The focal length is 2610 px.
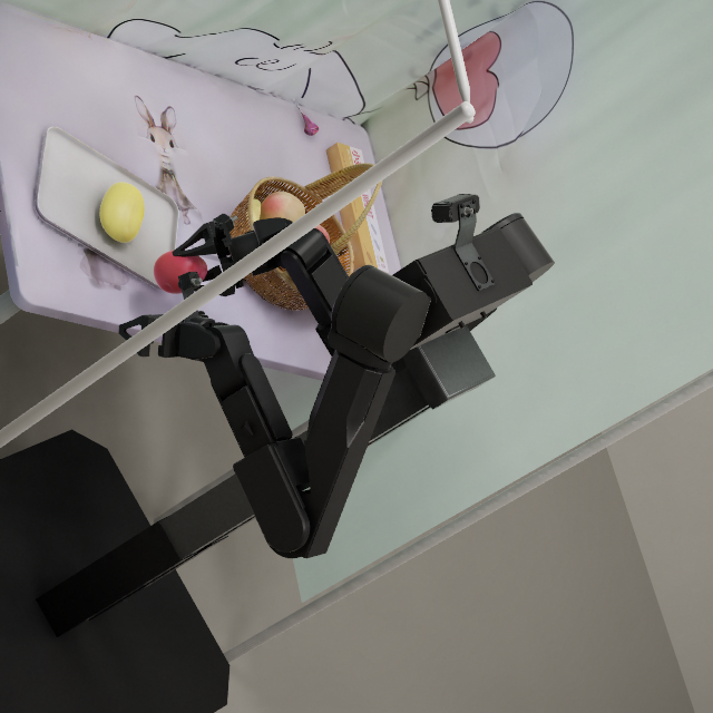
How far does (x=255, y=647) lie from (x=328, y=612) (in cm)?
38.7

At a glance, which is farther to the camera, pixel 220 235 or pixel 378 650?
pixel 378 650

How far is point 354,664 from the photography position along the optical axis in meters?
5.661

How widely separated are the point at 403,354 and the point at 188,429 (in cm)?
165.4

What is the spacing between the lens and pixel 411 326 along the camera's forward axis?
13.189 feet

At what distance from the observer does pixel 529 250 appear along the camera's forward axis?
4295 mm

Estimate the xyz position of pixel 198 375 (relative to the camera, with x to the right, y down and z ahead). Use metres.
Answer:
(-0.346, 0.043, 5.735)

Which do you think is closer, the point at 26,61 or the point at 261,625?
the point at 26,61

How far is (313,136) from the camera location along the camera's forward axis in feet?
16.841

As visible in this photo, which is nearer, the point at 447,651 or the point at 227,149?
the point at 227,149

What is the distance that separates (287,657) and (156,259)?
1.231 metres

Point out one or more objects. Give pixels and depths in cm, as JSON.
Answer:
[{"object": "yellow mango", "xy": [116, 199], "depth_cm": 453.6}]

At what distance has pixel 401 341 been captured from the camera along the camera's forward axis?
13.166ft

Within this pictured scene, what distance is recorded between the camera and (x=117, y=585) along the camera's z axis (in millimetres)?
4627

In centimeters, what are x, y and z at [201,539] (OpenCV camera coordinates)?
(-26.8, 31.6, 450.0)

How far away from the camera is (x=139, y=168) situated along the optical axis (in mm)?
4704

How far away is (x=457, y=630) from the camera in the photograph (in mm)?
5967

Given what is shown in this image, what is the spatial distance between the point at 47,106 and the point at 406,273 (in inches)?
34.59
